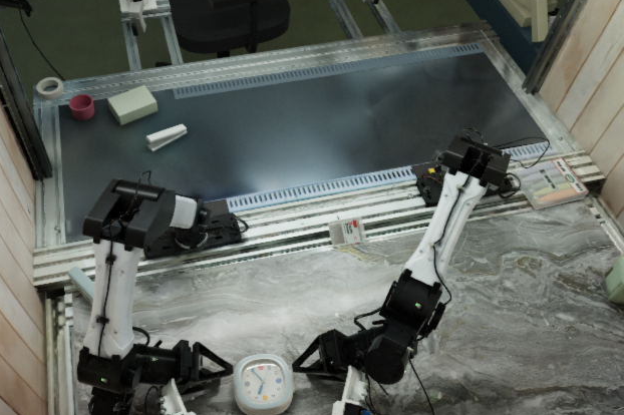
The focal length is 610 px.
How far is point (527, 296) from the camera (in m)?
1.180
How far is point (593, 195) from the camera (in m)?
1.395
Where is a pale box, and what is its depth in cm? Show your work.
Pixel: (131, 104)
Opposite edges: (112, 112), (153, 97)
Size in the image = √((153 − 112)² + (112 − 97)²) = 44 px
Actual size ≈ 10.5 cm
Distance from the camera = focal length × actual size ÷ size in the image = 610 × 10.5 ÷ 44 = 145.6 cm
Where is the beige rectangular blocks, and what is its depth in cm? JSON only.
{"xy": [522, 2], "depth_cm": 171.2}
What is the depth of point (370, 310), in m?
1.163
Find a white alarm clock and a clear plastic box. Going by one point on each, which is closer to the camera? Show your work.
White alarm clock: pixel (269, 375), depth ≈ 104.6 cm
Clear plastic box: pixel (352, 227), depth ≈ 126.2 cm
Comparison: 104.6 < 126.2
Closer to the camera: white alarm clock
